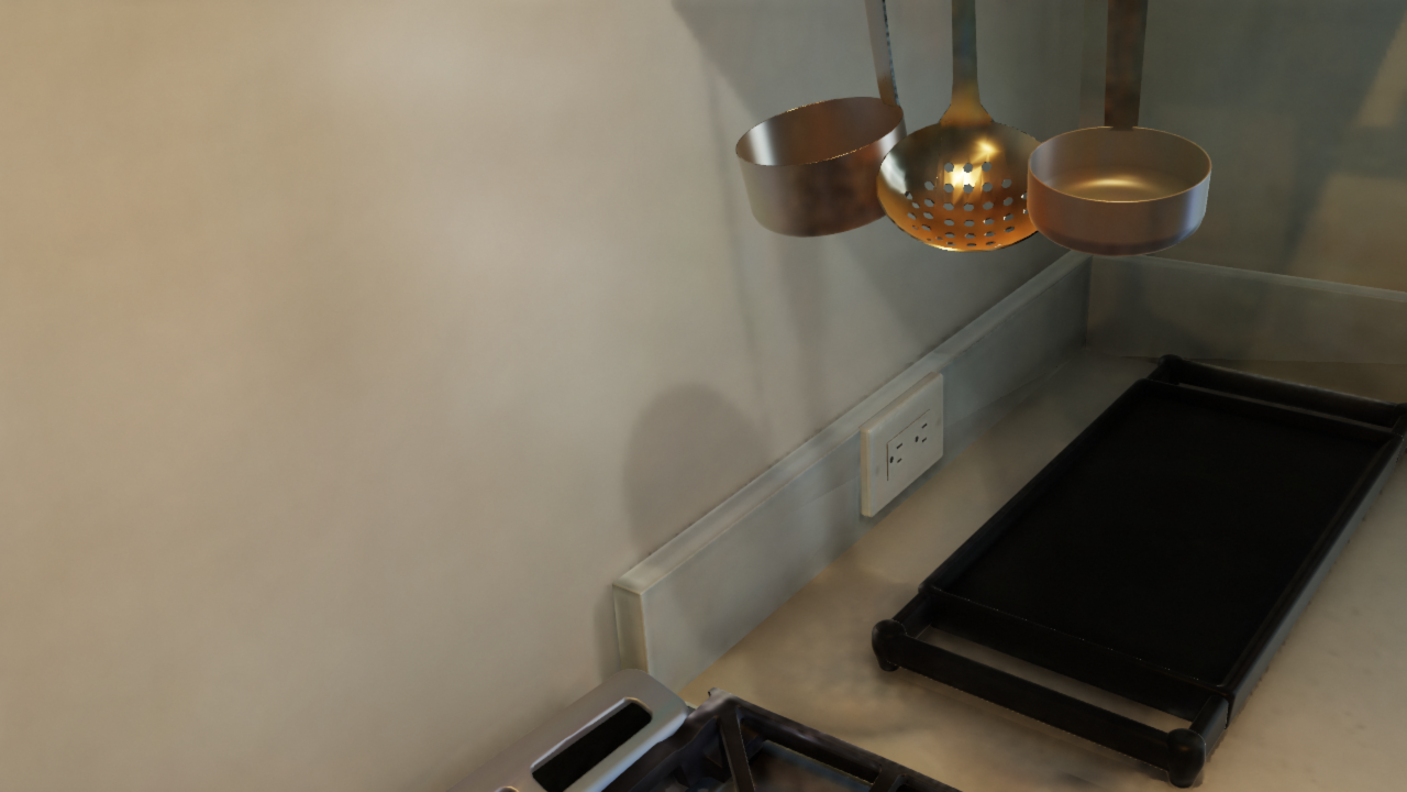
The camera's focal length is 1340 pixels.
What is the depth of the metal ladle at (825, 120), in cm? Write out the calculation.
True size ≈ 7.1 cm
Edges: (744, 134), (901, 108)
Size in the image = √((901 - 744)² + (134 - 108)²) = 159 px
Depth = focal length · true size / size in the image = 1340 · 7.1 / 159 = 59.8 cm
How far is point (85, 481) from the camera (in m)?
0.56
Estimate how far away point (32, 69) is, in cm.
50.3
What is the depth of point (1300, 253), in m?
1.20
